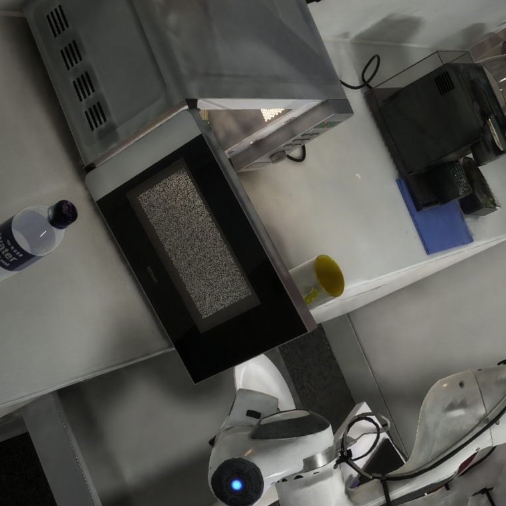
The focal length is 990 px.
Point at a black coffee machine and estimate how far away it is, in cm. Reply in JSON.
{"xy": [426, 151], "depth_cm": 229.6}
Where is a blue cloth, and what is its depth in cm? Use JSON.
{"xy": [449, 228], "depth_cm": 243.1}
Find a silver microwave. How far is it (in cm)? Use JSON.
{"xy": [293, 95], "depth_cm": 162.6}
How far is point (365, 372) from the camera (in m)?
3.349
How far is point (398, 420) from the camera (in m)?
3.319
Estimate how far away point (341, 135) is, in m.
2.207
